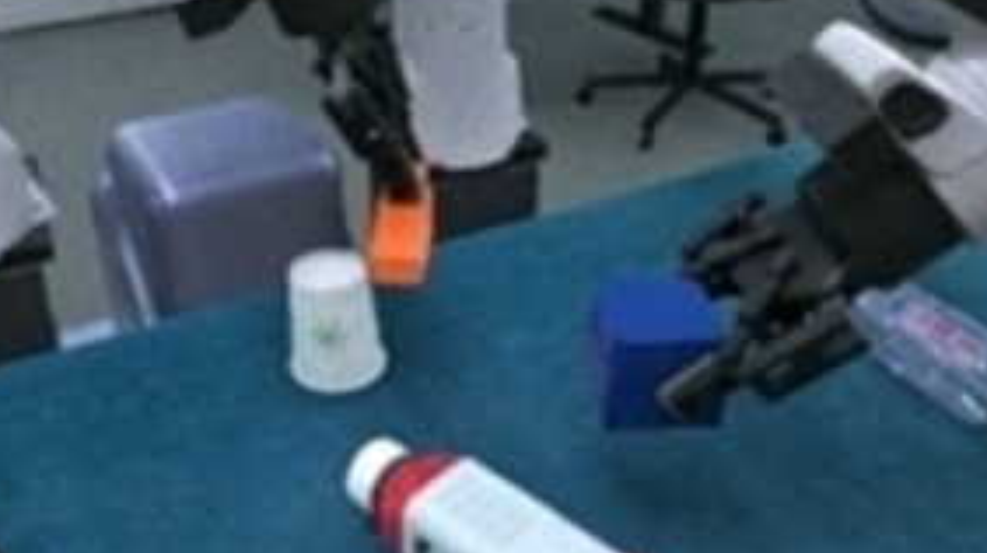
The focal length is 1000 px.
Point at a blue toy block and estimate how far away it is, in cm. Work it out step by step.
Pixel: (677, 337)
Endpoints: (654, 280), (654, 429)
Size in pixels = 429 - 280 = 149 px
True size: about 8.2 cm
Distance = focal length * true size / size in pixels = 1000 * 8.2 / 149 = 55.0 cm
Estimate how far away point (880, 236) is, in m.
0.485
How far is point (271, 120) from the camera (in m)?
1.086
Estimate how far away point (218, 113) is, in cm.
110.7
